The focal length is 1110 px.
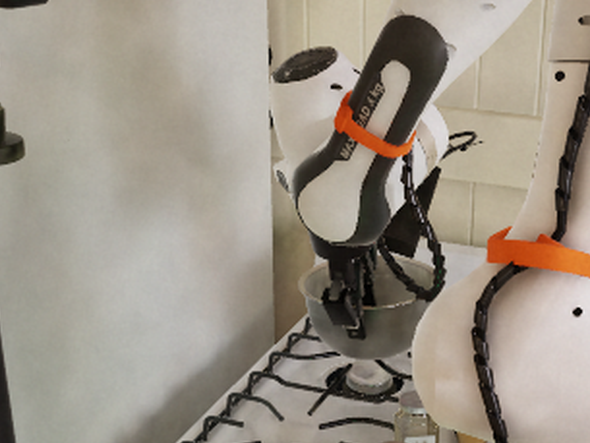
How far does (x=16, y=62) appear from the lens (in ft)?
3.44

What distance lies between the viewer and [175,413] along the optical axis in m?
1.42

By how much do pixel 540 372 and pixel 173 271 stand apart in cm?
77.2

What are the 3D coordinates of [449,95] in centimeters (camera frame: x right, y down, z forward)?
(21.3, -17.3, 152.0)

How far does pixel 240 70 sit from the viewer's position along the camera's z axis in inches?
57.74

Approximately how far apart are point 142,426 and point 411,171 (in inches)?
21.74

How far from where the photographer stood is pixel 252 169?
1.54 meters

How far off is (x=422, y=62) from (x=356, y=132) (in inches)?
3.61

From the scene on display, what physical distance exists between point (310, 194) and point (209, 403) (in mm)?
583

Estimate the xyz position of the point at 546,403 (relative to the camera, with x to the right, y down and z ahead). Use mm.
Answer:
(153, 110, 658)

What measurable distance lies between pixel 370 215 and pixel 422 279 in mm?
440

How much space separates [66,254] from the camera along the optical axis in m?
1.16

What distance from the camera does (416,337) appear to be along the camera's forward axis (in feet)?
2.33

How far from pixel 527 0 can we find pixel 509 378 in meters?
0.35

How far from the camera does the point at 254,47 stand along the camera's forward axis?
4.901ft

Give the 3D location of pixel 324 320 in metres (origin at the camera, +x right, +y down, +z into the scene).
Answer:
(0.035, 0.120, 1.337)

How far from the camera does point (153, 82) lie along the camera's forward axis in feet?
4.18

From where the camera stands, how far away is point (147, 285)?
1.32 m
